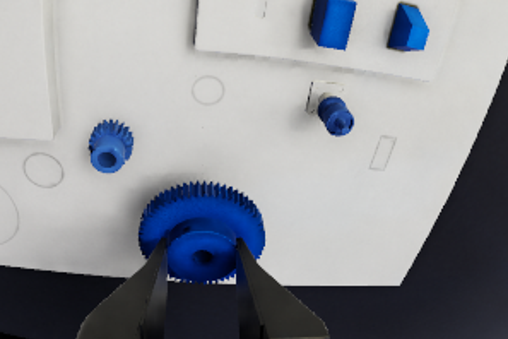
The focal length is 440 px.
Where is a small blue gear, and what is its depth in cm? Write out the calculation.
Position in the image: (115, 146)
Endpoints: (104, 172), (117, 119)
Apparent span = √((117 - 104)² + (172 - 119)²) = 55 px
Real span ≈ 2.7 cm
Depth = focal length · real span / apparent span = 440 · 2.7 / 55 = 21.6 cm
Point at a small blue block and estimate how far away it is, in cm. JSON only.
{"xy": [409, 26], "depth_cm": 16.1}
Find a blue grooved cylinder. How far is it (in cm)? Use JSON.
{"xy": [330, 105], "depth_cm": 19.0}
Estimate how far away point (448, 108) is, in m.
0.21
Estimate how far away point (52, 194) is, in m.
0.24
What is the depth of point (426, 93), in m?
0.20
